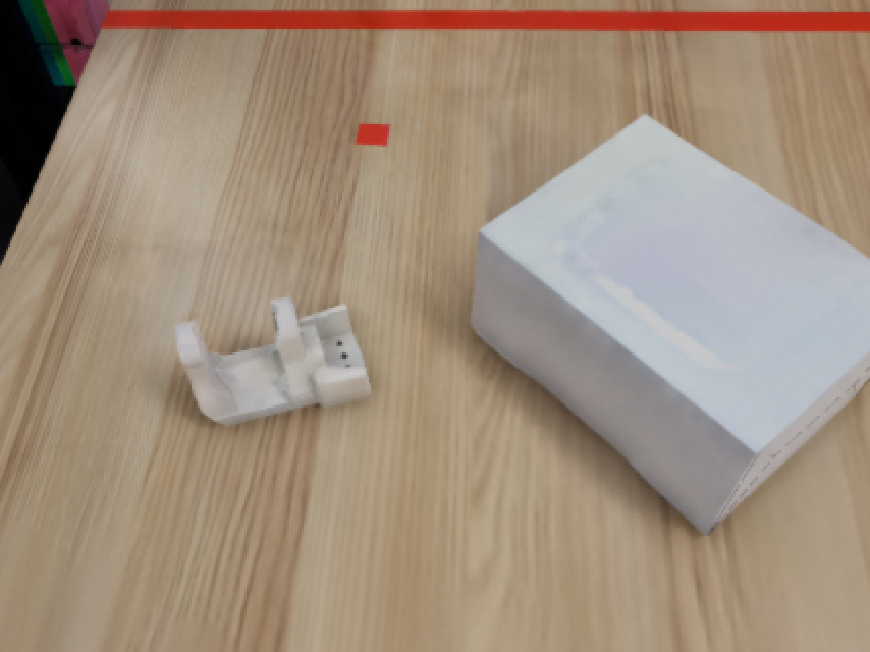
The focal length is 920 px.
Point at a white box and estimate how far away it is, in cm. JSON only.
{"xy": [595, 265], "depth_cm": 40.4}
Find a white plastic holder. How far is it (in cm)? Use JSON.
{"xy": [267, 388], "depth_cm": 45.6}
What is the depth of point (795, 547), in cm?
40.6
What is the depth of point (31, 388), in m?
0.48
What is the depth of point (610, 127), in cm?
56.3
